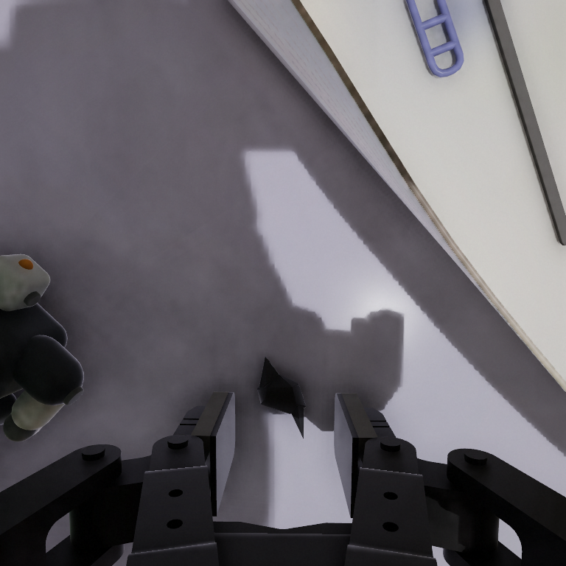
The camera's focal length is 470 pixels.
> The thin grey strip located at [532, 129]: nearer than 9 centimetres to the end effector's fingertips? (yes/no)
No.
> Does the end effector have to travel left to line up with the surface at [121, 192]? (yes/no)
Yes.
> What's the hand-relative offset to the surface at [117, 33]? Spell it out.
Left: five centimetres; up: thirteen centimetres; forward: one centimetre.
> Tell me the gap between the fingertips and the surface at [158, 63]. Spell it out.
Thirteen centimetres.
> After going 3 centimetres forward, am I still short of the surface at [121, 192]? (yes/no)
No.
